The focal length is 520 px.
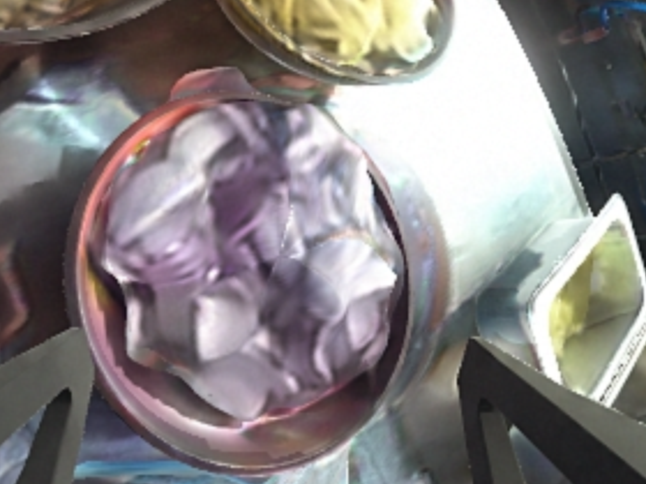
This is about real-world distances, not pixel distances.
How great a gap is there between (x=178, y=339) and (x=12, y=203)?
0.096 metres

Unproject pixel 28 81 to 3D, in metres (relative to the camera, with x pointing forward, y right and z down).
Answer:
(0.208, -0.136, -0.077)

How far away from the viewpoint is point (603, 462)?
0.062 meters

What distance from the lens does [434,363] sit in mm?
320

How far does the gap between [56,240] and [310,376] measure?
0.428ft

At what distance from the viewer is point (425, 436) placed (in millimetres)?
309

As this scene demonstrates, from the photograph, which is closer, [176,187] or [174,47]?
[176,187]

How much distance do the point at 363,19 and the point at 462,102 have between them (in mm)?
147

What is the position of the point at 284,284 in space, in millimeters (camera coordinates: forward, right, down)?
(224, -16, 18)

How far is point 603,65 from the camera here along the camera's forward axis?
1663 mm

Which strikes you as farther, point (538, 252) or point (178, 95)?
point (538, 252)

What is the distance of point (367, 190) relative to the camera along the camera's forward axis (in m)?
0.255

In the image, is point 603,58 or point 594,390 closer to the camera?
point 594,390

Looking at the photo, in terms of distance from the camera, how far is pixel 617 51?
1.596 m

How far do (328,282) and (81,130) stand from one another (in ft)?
0.440

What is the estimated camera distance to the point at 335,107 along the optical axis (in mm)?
304

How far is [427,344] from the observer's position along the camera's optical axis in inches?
12.54
